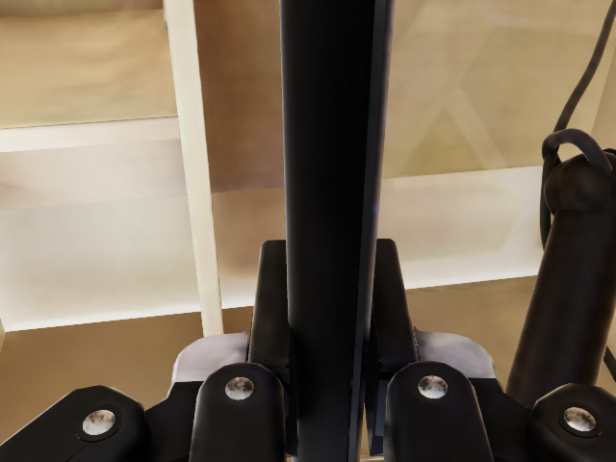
Measure the straight-line distance from the dark cable at <606, 26> to the surface at <19, 319>.
759 millimetres.
please estimate depth for the surface at <349, 322>
103 millimetres.
Distance from camera: which is greater, the dark cable at <606, 26> or the surface at <405, 216>?
The surface at <405, 216>.
Can you measure the surface at <238, 421> to the surface at <495, 1>?
681 millimetres.
Could you estimate how far the surface at <304, 418> is from the camera?
119 millimetres.
How much further from the lens than the surface at <238, 421> is the surface at <19, 319>?
787 millimetres.
